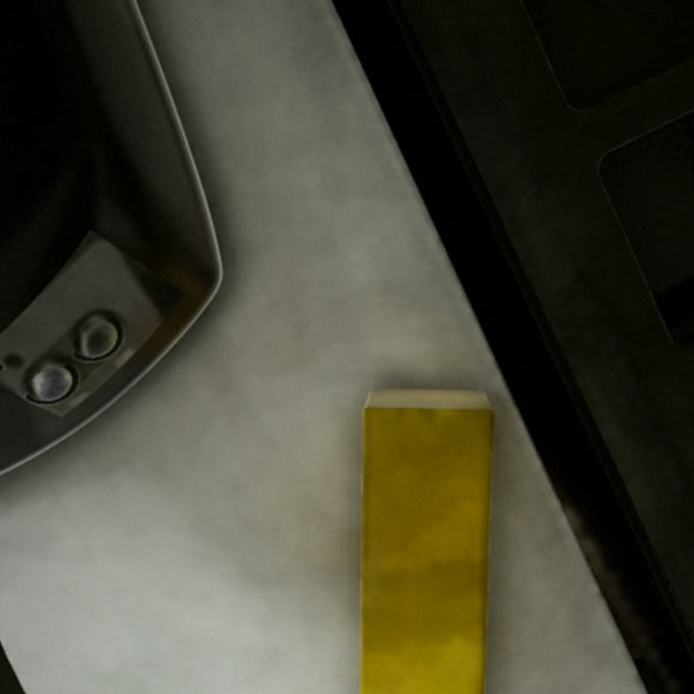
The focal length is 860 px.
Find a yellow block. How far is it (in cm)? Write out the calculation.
Location: (440, 447)
Opposite edges: (361, 569), (488, 571)
Apparent size = sqrt((488 - 361)^2 + (571 - 569)^2) = 127 px
Real size: about 2.8 cm
Depth = focal length * real size / apparent size = 860 * 2.8 / 127 = 19.0 cm
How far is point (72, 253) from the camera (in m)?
0.16
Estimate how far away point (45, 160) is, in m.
0.15
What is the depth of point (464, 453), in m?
0.18
